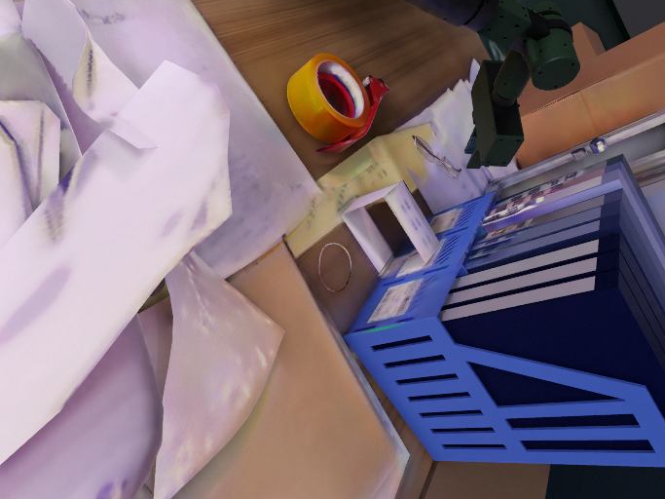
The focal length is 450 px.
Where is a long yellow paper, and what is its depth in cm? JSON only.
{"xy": [396, 149], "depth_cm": 77.2}
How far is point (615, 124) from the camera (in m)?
1.00
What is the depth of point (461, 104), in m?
1.03
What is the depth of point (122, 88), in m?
0.33
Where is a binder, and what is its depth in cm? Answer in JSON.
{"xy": [603, 247], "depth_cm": 42.4}
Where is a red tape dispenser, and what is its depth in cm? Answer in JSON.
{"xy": [317, 93], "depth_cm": 58.5}
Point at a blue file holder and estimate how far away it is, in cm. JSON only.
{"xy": [419, 286], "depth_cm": 54.7}
